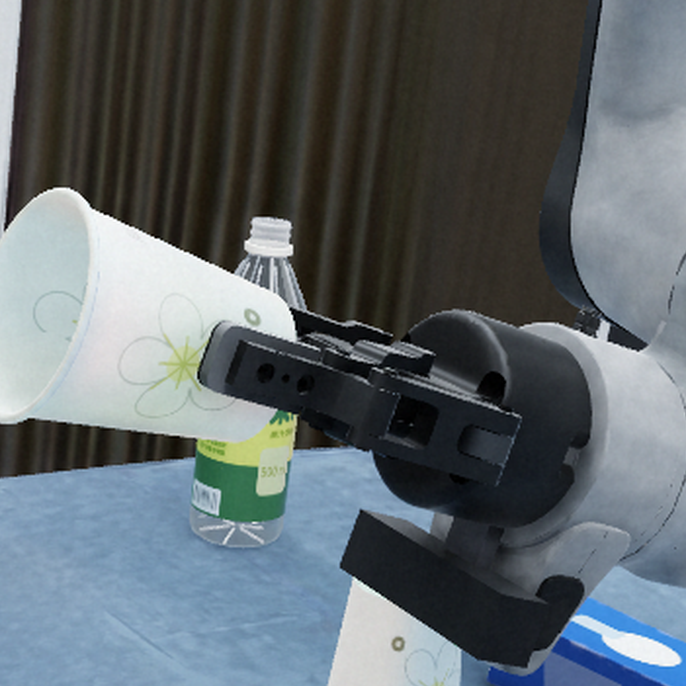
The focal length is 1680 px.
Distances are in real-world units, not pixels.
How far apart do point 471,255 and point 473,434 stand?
1.05 metres

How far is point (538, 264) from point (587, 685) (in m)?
0.77

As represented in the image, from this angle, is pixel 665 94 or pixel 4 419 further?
pixel 665 94

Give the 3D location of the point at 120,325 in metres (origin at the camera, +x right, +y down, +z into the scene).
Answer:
(-0.066, -0.005, 0.500)

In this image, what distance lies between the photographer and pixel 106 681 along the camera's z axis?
2.917ft

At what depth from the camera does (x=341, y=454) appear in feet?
4.39

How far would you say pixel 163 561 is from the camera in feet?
3.49

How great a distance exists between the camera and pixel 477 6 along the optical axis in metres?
1.53

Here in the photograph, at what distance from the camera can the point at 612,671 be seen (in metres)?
0.87

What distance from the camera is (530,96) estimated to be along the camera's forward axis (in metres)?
1.56

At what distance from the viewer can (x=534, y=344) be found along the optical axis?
0.62 m

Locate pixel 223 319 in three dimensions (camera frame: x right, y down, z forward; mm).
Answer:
(-37, -7, 528)

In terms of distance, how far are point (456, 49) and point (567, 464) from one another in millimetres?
963

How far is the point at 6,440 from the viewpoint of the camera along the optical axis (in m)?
1.52

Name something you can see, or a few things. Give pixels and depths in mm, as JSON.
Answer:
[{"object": "blue light bulb box", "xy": [583, 677], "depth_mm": 887}]

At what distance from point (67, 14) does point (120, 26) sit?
0.05 meters

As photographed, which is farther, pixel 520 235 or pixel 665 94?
pixel 520 235

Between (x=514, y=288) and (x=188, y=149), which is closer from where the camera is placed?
(x=188, y=149)
